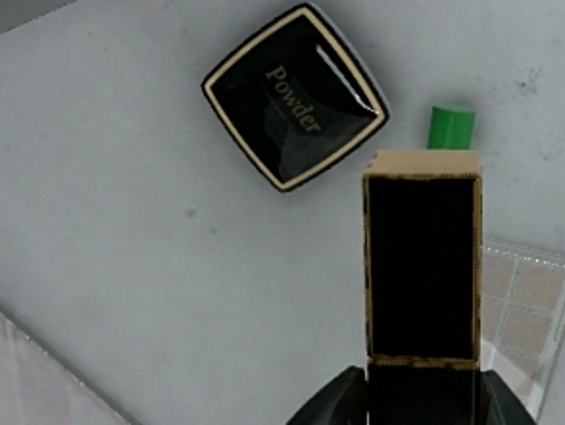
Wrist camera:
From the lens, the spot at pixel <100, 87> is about 35 cm away.
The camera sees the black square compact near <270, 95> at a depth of 30 cm.
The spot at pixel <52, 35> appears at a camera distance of 35 cm.
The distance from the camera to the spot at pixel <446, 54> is 30 cm.
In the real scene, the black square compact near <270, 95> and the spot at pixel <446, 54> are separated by 8 cm, point to point.
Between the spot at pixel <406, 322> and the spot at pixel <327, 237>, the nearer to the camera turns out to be the spot at pixel <406, 322>.
